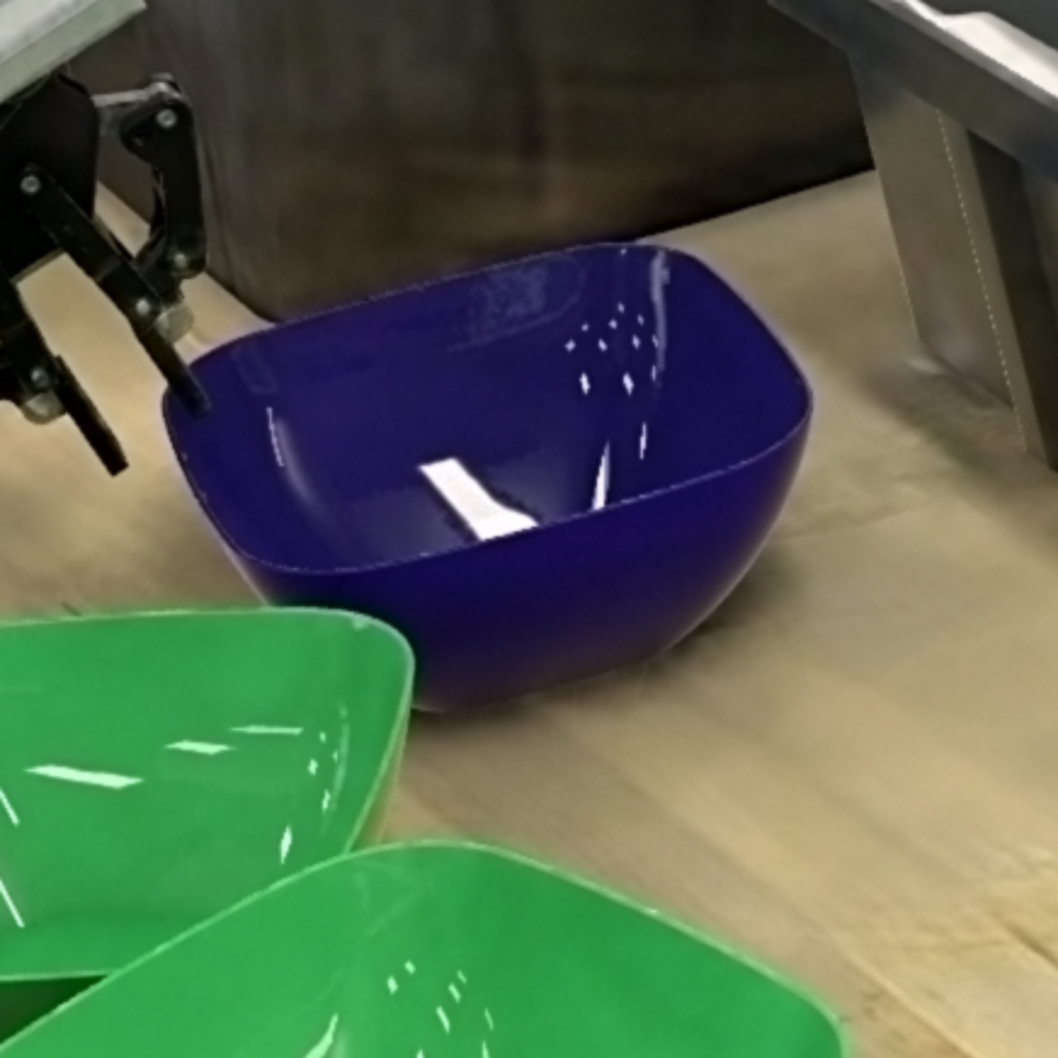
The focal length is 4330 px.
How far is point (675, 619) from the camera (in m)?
1.379
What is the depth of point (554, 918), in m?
1.117
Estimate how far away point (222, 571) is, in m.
1.519
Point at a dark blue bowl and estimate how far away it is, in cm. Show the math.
Position in the image: (636, 447)
Edges: (230, 558), (812, 392)
Apparent size = sqrt((812 - 230)^2 + (558 - 392)^2) = 605 px
Physical size: about 19.9 cm
Distance from the camera = focal length * physical size / apparent size = 4330 * 19.9 / 605 = 142.4 cm
